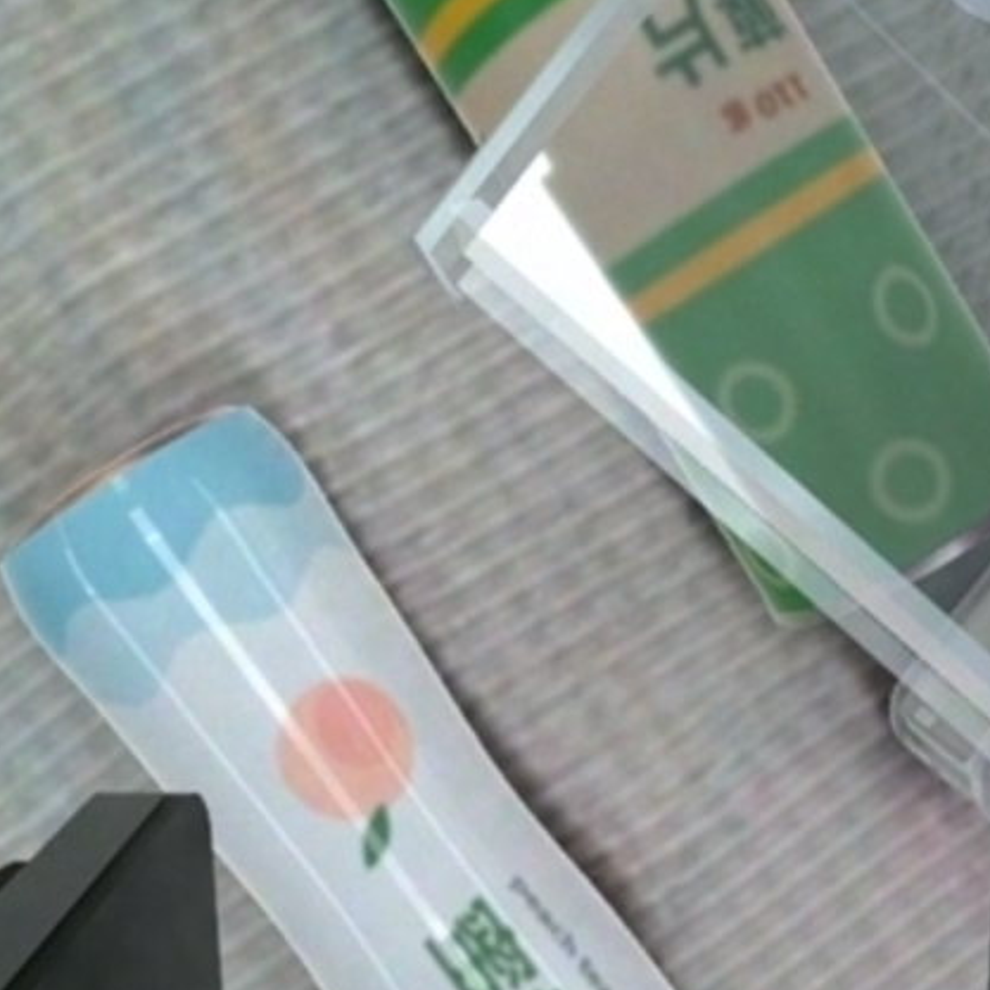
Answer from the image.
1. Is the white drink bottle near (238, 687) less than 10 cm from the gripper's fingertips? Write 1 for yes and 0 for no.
0
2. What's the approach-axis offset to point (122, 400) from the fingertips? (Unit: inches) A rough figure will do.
9 in.
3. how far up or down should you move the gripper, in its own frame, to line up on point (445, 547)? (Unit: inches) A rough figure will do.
1 in down.
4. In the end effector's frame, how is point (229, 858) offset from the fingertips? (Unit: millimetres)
76 mm left; 72 mm down; 167 mm forward.
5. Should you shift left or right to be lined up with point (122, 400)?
Left.
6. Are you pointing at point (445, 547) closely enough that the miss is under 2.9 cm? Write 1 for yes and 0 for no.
0
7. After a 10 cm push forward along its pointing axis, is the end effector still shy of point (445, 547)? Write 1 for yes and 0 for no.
1
